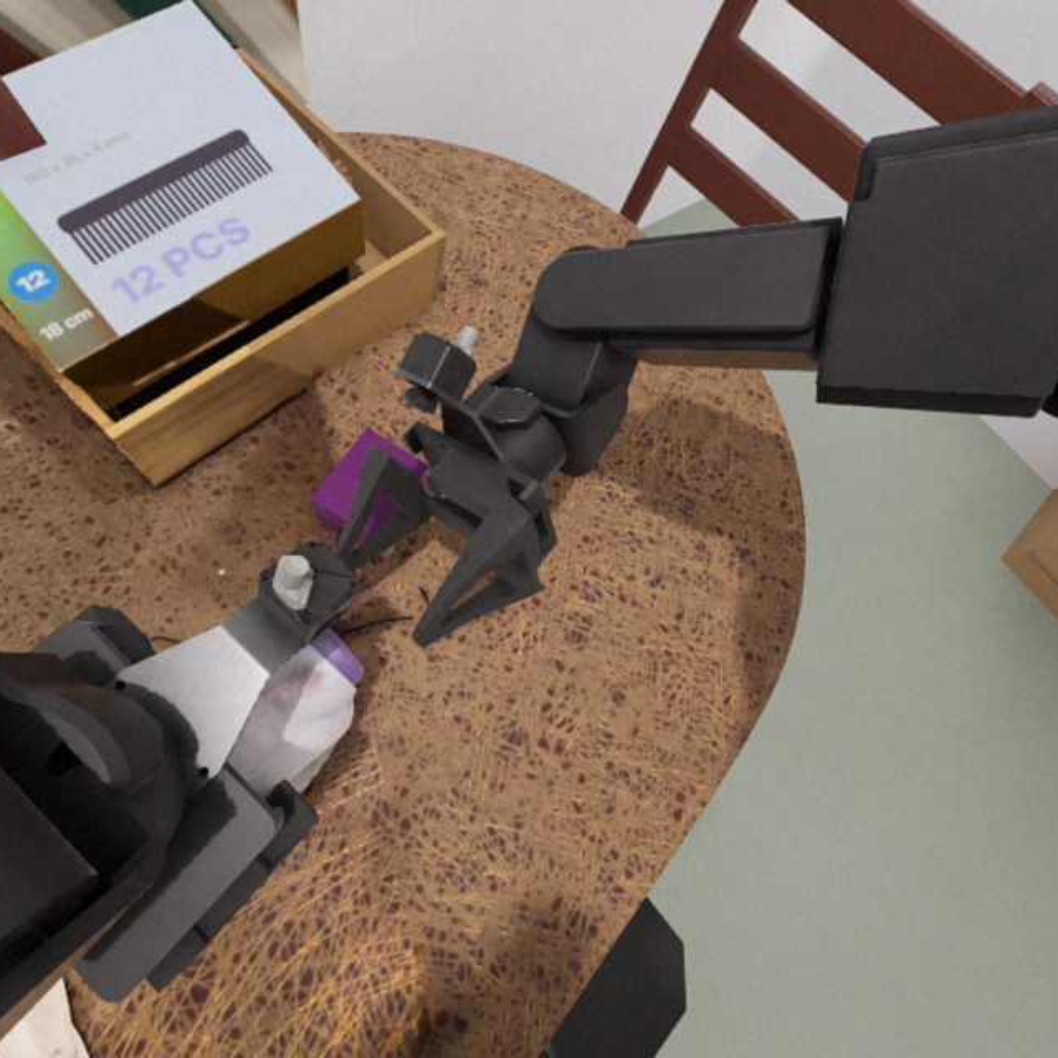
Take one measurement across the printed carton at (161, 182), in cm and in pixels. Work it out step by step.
Physical size ≈ 25.4 cm
Opposite edges: (6, 307), (271, 94)
Size in the image = sqrt((271 - 6)^2 + (307 - 94)^2) = 340 px
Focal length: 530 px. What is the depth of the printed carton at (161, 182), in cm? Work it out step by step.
Distance from the camera = focal length * physical size / size in the image = 530 * 25.4 / 340 = 39.6 cm
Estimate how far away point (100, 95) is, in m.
0.395
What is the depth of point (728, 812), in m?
1.182
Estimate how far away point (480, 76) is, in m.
0.897
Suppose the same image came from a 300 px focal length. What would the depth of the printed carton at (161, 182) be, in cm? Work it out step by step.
Distance from the camera = focal length * physical size / size in the image = 300 * 25.4 / 340 = 22.4 cm
